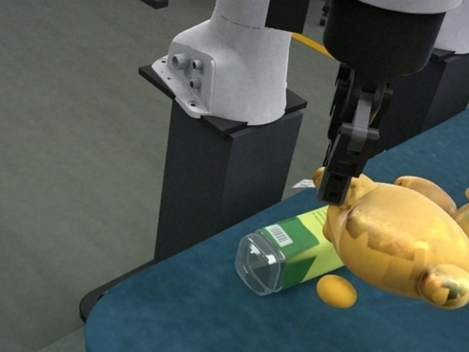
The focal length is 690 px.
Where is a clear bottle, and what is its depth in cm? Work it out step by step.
Location: (273, 248)
Opposite edges: (277, 222), (297, 283)
Size in pixels = sqrt((297 - 277)^2 + (283 - 222)^2) = 64 px
Actual size ≈ 6.8 cm
Depth = focal length * actual size / size in pixels = 690 * 6.8 / 64 = 73.3 cm
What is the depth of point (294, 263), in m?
0.708
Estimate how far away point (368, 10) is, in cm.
44.4
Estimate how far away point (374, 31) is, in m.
0.448
